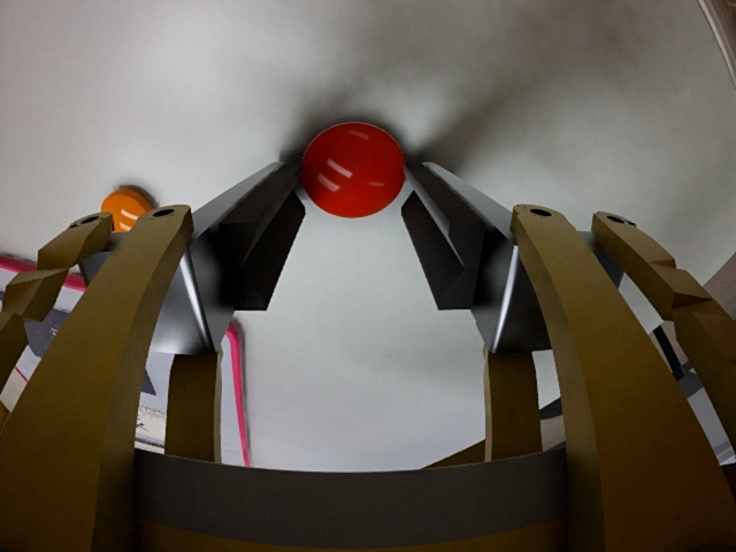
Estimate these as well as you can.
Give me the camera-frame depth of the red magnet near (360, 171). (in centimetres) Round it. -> 12 cm
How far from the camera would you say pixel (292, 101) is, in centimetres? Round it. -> 11 cm
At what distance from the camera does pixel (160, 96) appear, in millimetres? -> 100 mm
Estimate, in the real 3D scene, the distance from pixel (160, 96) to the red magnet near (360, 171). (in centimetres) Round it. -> 8 cm
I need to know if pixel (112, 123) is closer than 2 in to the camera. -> Nope
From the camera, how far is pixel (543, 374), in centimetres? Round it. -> 25 cm
